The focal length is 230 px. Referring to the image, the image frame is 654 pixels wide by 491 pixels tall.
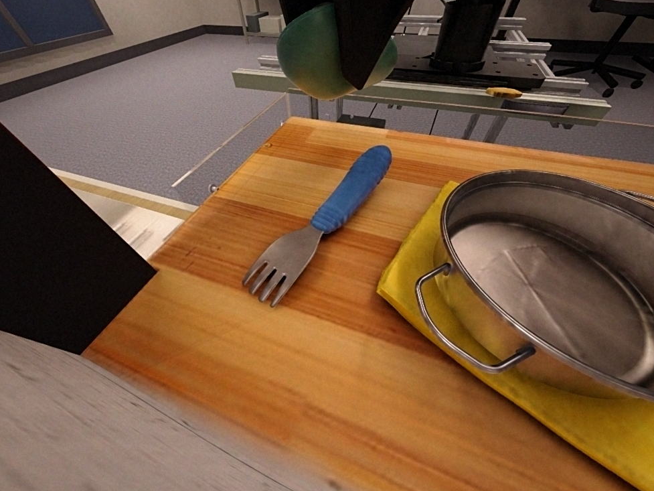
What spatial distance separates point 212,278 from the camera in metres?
0.125

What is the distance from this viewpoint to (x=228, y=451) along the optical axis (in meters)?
0.076

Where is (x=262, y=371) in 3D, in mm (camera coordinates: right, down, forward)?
(-28, 53, 97)

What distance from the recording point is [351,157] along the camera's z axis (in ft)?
0.656

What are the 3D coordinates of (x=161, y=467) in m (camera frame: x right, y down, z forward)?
(-0.032, 0.042, 0.044)

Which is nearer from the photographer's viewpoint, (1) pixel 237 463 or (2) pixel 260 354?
(1) pixel 237 463

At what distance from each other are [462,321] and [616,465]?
0.056 m

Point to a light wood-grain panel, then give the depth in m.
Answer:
(132, 191), 0.359 m

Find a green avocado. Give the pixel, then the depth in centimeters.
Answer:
(302, 44), 10.7 centimeters

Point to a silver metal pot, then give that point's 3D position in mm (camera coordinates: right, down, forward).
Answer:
(563, 304), at (103, 26, 106)

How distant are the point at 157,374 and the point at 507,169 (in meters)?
0.257

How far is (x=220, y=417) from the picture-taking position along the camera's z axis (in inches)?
3.44

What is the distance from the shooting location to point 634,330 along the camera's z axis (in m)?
0.099

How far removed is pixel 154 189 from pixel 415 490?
142.2 cm

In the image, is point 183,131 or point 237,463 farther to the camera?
point 183,131

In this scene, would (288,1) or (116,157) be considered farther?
(116,157)

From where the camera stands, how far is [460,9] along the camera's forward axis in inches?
10.51

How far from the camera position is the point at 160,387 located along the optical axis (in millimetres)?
93

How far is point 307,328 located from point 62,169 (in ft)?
6.244

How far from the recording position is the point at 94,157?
1.320 metres
